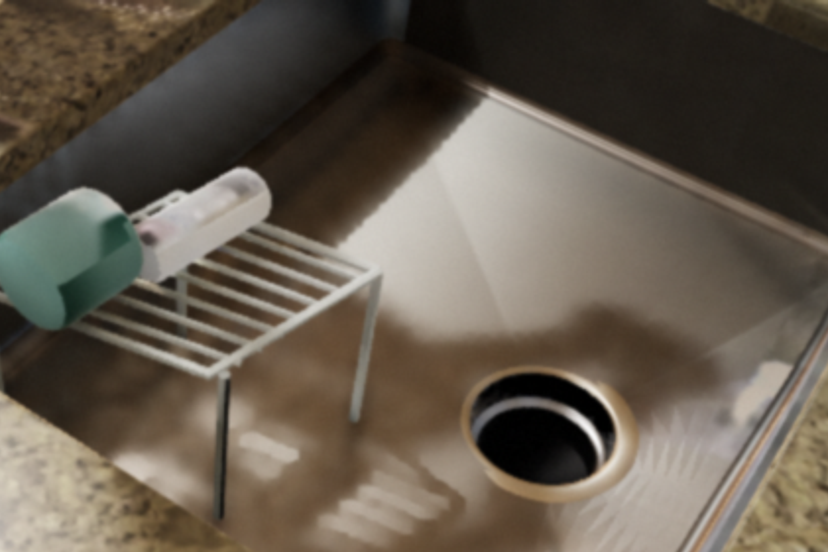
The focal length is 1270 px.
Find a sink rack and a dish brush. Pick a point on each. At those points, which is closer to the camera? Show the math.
Sink rack: pixel (372, 276), depth ≈ 64.9 cm
Dish brush: pixel (65, 258), depth ≈ 57.2 cm
Comparison: 57.2 < 64.9
Answer: dish brush
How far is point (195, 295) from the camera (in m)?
0.793
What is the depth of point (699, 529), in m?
0.702
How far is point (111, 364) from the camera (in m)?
0.750
